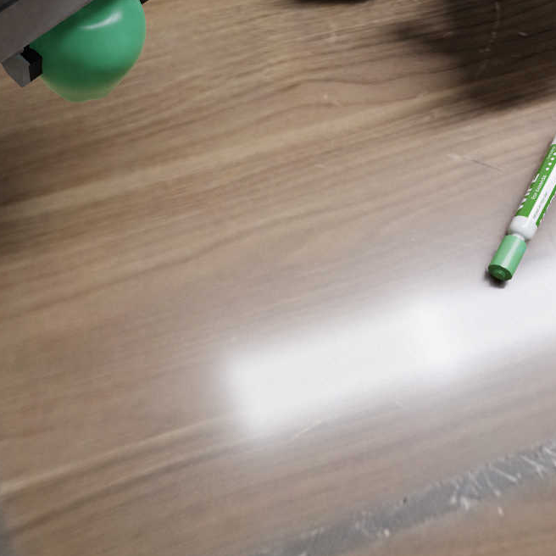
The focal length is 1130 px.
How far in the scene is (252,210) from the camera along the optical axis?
73.1 cm

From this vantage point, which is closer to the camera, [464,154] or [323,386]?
[323,386]

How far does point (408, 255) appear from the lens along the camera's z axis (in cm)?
73.1

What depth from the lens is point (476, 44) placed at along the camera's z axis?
31.78 inches

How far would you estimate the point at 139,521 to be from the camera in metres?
0.641

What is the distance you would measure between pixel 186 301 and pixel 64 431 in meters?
0.110

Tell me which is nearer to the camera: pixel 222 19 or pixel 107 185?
pixel 107 185

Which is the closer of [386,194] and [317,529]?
[317,529]

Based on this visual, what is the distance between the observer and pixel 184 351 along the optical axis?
0.686 m

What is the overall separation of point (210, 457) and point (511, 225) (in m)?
0.248

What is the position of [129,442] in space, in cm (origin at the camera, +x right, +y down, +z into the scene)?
(-8.7, 9.7, 65.9)

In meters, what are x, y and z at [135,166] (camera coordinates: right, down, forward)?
(-0.094, -0.073, 0.735)

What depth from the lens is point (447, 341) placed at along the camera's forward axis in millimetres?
709

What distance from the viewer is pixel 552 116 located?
0.789 meters

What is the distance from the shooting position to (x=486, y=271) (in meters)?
0.733

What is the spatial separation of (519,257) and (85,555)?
0.326m

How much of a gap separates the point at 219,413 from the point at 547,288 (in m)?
0.230
